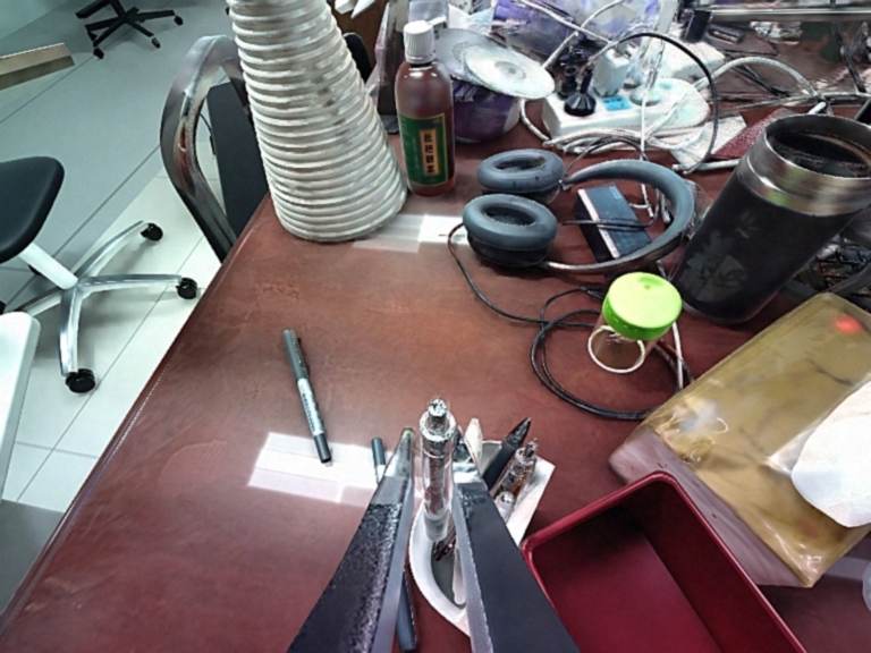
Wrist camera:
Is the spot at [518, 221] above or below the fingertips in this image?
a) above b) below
a
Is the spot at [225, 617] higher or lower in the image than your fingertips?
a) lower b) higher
a
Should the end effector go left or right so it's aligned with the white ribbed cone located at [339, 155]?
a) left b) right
a
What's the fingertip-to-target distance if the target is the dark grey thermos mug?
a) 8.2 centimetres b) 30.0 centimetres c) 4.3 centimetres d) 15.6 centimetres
b
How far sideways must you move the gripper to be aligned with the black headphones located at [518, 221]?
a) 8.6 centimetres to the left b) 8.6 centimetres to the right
b
